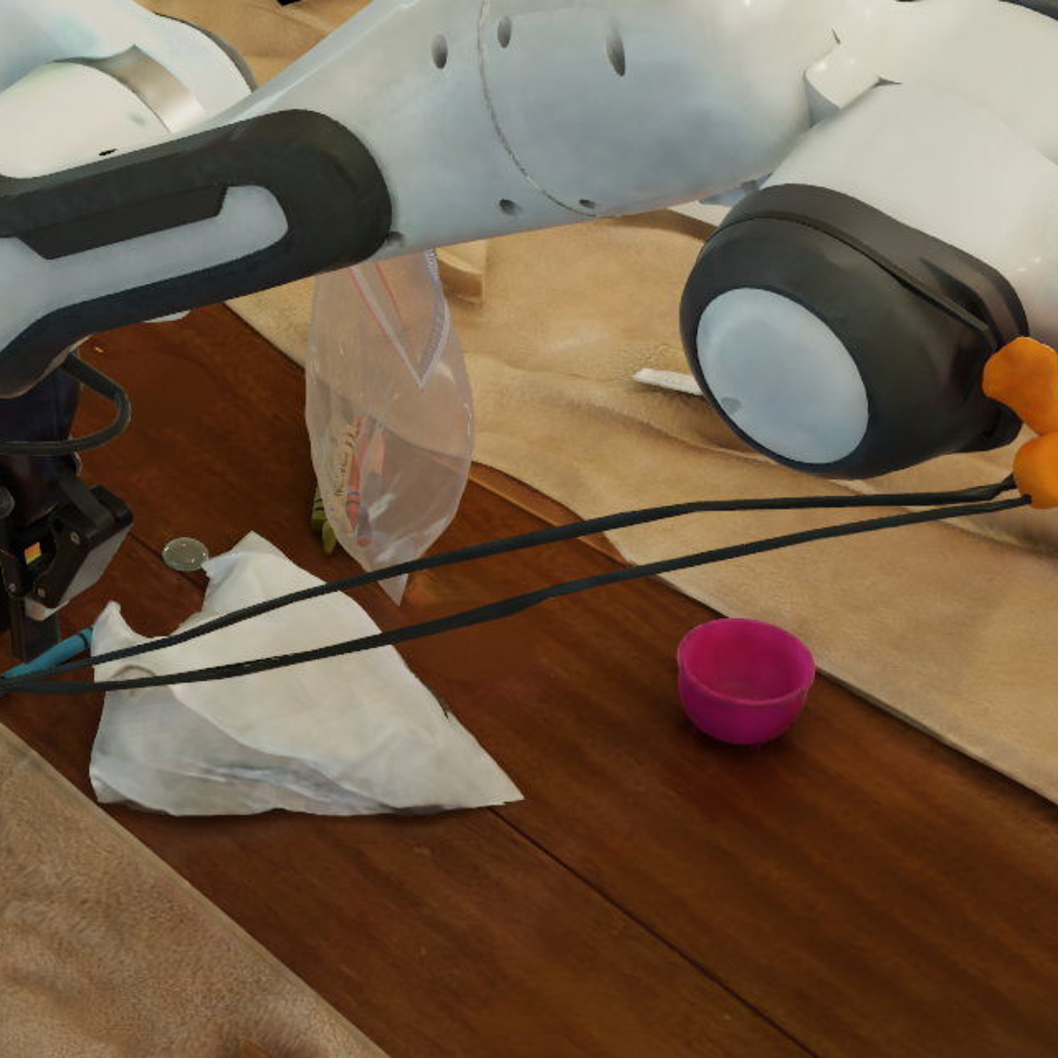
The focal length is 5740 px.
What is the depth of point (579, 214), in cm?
201.0
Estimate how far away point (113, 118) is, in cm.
215.6
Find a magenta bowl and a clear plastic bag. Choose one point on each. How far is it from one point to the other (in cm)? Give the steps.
Magenta bowl: at (734, 690), depth ~ 249.5 cm
Clear plastic bag: at (394, 420), depth ~ 248.9 cm
Gap in the image plane ~ 18.9 cm
Depth gap = 249.5 - 248.9 = 0.6 cm
Total distance = sqrt(gap in the image plane**2 + depth gap**2) = sqrt(18.9**2 + 0.6**2) = 18.9 cm
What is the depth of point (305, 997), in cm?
229.0
